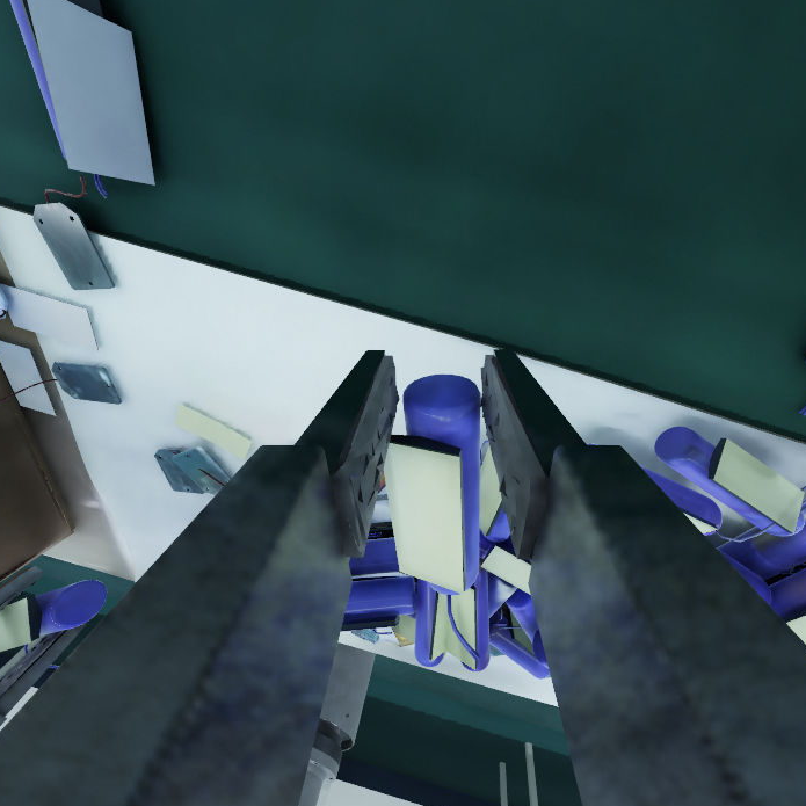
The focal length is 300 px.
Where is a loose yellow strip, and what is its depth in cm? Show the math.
Pixel: (215, 430)
Edges: (176, 413), (248, 449)
Size in pixels = sqrt((248 - 176)**2 + (449 - 413)**2) = 80 px
Actual size ~ 4.5 cm
Distance from the camera = focal length * actual size / size in pixels = 300 * 4.5 / 80 = 16.9 cm
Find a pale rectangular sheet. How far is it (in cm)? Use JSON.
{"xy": [121, 147], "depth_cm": 11.6}
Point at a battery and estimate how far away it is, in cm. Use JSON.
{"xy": [438, 398], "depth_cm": 6.7}
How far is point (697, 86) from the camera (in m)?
0.096
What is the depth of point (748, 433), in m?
0.138
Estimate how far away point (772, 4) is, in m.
0.087
